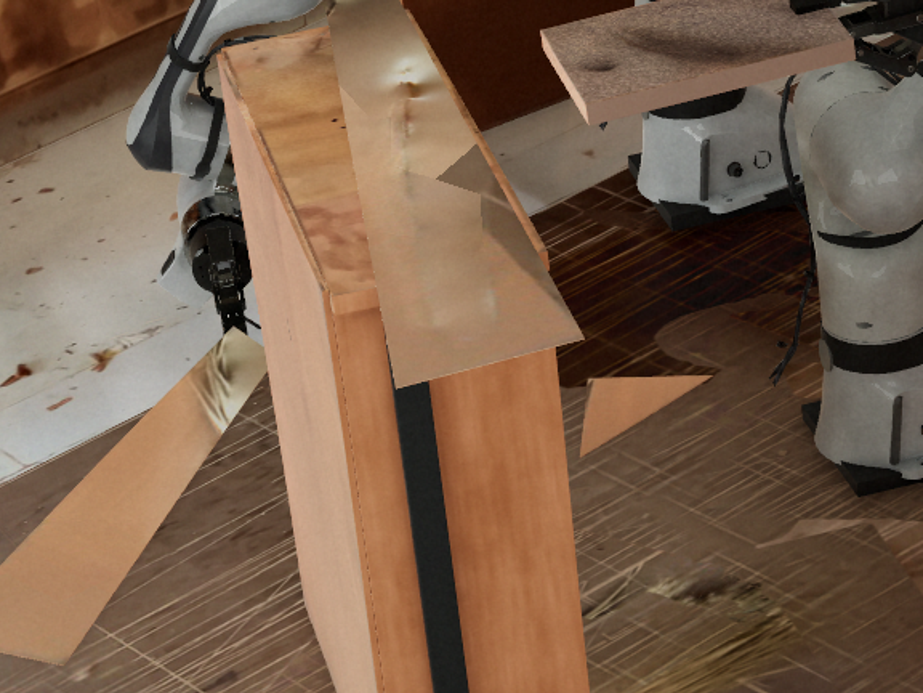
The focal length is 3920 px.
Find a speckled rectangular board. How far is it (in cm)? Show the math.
Location: (622, 45)
Edge pixels: (560, 78), (833, 11)
Size in the image = sqrt((833 - 560)^2 + (78 - 11)^2) = 281 px
Actual size: about 22.9 cm
Depth = focal length * actual size / size in the image = 3920 * 22.9 / 281 = 319.5 cm
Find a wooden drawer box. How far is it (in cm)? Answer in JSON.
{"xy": [436, 493], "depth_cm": 327.5}
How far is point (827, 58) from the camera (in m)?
3.15
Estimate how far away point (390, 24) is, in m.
3.61
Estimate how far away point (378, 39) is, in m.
3.59
